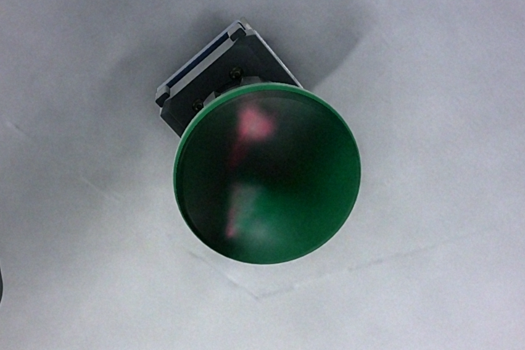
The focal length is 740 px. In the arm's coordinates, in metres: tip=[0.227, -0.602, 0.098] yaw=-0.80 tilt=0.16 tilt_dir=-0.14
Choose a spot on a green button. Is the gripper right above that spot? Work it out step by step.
Green button: at (253, 123)
Where the gripper would land: (247, 197)
Error right in the picture ≈ 0.002 m
Error up in the picture ≈ 0.015 m
Picture right, in the arm's axes = (cos(yaw), sin(yaw)) = (cos(-0.80), sin(-0.80)) = (0.697, -0.717)
Picture up, in the arm's axes = (-sin(yaw), cos(yaw)) = (0.717, 0.697)
Move = error right × picture right + error up × picture up = 0.002 × (0.697, -0.717) + 0.015 × (0.717, 0.697) = (0.012, 0.009) m
Target = tip + move = (0.227, -0.602) + (0.012, 0.009) = (0.239, -0.593) m
Distance to move = √(0.012² + 0.009²) = 0.015 m
Lined up (within 0.02 m)? 0.015 < 0.02, so yes
